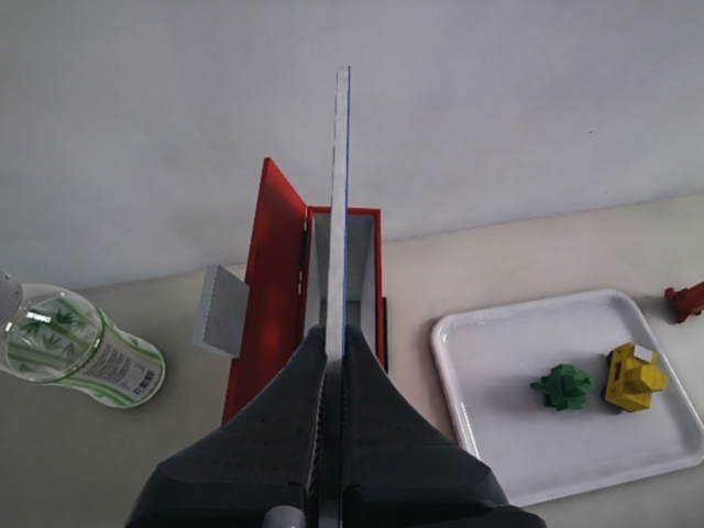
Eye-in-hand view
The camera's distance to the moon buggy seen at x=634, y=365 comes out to 41.2 centimeters.
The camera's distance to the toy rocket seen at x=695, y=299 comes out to 45.9 centimeters.
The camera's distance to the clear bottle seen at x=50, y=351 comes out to 26.7 centimeters.
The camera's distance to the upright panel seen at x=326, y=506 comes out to 8.9 centimeters.
